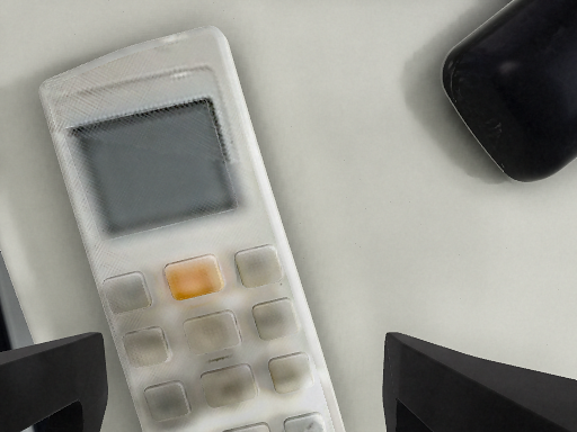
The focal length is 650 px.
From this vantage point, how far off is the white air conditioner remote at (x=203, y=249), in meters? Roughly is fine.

Maybe 0.14 m.

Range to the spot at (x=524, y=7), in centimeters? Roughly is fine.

Maybe 14 cm.

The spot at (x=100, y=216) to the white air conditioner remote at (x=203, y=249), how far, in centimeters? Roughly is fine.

It comes to 2 cm.

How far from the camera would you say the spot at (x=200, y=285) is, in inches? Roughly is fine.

About 6 in from the camera.

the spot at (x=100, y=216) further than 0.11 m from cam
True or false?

True

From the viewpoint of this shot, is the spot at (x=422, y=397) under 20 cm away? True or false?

True

